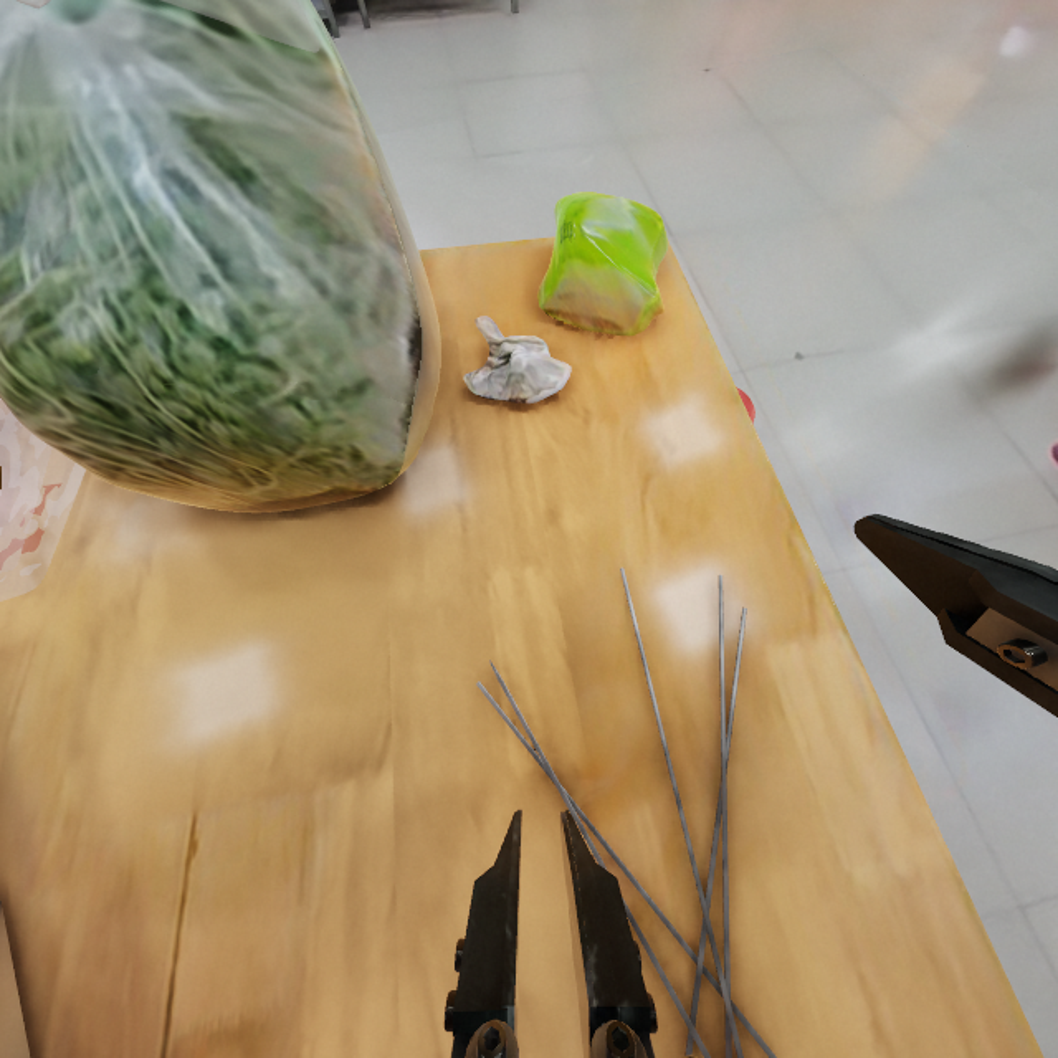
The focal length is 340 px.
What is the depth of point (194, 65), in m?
0.148
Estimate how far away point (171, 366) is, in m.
0.135
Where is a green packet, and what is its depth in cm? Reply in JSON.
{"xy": [633, 245], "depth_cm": 26.7}
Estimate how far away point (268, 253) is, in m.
0.147
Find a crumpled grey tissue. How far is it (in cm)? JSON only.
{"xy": [529, 364], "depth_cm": 24.7}
